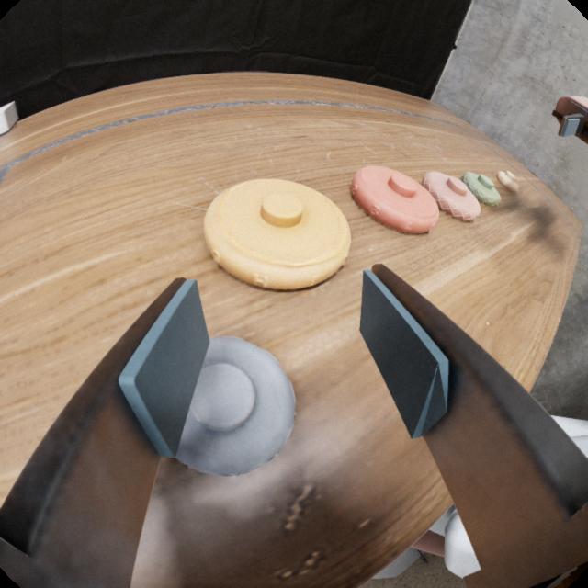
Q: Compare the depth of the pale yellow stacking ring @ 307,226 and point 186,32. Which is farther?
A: Point 186,32, by depth.
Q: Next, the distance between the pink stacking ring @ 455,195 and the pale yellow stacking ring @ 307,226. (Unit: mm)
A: They're about 189 millimeters apart.
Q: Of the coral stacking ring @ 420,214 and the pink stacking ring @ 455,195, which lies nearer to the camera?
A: The coral stacking ring is closer to the camera.
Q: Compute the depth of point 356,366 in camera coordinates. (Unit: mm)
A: That's 134 millimeters.
